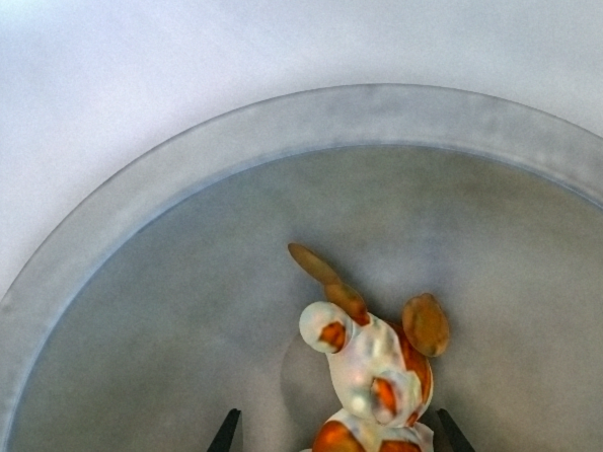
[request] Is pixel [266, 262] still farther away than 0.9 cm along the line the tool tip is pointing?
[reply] Yes
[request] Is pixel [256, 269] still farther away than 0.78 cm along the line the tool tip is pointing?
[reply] Yes
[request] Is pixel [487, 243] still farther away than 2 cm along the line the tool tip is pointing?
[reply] No
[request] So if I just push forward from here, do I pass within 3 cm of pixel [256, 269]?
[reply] No
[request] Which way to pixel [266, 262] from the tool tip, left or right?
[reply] Left
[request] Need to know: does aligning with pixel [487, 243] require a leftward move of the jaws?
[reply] No
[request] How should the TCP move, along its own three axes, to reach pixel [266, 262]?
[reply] 2.1 cm to the left, 3.9 cm up, 2.0 cm forward
